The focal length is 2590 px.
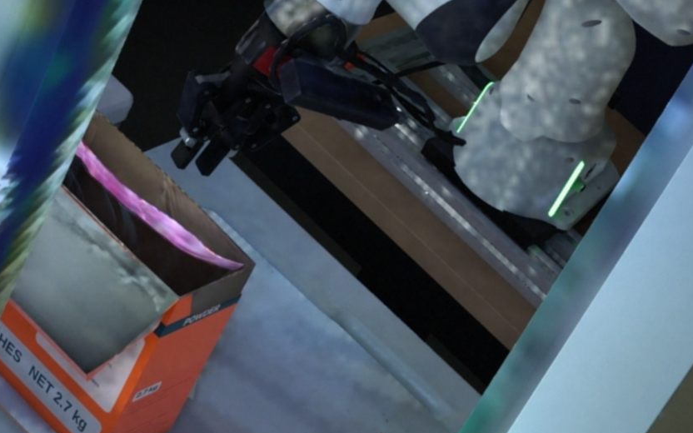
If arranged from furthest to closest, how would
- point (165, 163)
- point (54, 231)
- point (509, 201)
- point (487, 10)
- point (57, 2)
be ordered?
point (509, 201) > point (165, 163) > point (487, 10) > point (54, 231) > point (57, 2)

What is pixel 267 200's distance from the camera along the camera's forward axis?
2664mm

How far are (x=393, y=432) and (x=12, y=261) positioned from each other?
90.5 centimetres

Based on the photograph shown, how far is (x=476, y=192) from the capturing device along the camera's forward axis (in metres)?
2.883

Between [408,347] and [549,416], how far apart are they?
1276mm

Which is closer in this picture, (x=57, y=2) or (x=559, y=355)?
(x=559, y=355)

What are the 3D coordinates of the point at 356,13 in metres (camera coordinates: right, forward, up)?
(0.009, 2.370, 0.185)

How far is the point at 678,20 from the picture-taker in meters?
2.659

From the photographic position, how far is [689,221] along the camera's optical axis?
122.4cm

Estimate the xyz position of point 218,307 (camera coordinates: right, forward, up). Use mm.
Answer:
(-110, 2224, -78)

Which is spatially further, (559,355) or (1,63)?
(1,63)

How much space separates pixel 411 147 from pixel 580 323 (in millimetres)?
1670

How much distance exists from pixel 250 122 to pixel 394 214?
46.0 centimetres

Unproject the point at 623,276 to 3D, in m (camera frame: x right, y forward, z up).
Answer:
(0.134, 1.256, -0.029)

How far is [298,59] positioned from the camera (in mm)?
2347

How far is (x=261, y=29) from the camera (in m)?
2.402

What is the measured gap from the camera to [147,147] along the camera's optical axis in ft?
13.771

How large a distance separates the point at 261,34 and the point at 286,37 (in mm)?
25

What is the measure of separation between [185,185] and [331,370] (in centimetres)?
26.6

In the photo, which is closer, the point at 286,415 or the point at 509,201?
the point at 286,415

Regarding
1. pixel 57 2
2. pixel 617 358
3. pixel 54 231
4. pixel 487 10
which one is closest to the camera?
pixel 617 358

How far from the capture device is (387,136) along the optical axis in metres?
2.928

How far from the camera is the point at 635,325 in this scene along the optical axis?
1.259m
